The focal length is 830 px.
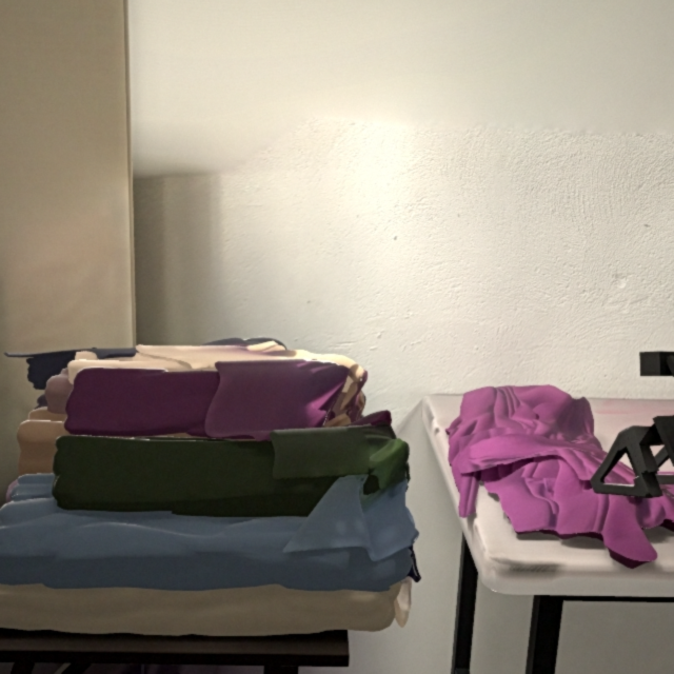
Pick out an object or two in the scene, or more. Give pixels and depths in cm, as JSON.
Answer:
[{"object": "plum fabric", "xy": [130, 401], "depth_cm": 96.6}, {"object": "blue fabric", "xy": [380, 523], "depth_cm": 87.4}, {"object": "folded green fabric", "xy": [174, 467], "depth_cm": 89.4}, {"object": "cream folded fabric", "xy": [377, 611], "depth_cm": 84.7}, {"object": "dark fabric", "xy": [45, 370], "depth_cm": 109.5}]

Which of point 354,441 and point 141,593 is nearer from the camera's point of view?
point 141,593

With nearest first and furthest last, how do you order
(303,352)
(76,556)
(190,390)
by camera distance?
(76,556)
(190,390)
(303,352)

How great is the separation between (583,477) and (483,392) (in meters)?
0.338

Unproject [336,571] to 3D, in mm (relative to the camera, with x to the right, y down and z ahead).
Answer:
(-1, 232, 825)

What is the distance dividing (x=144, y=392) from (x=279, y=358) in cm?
16.8

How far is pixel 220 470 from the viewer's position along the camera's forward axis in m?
0.892

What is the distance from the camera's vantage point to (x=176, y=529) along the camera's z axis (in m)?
0.854

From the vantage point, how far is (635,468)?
2.563 ft

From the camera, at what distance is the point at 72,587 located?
823 millimetres

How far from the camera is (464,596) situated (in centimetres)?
155.9

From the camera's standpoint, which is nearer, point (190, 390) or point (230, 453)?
point (230, 453)

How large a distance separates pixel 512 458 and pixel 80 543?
2.012 feet

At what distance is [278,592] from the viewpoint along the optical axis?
2.757 ft

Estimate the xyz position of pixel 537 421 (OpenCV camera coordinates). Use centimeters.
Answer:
(30.5, 12.9, 126.9)

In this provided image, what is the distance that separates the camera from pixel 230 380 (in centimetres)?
97.0

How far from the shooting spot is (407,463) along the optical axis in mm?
911

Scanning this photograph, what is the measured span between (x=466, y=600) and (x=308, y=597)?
0.811 meters
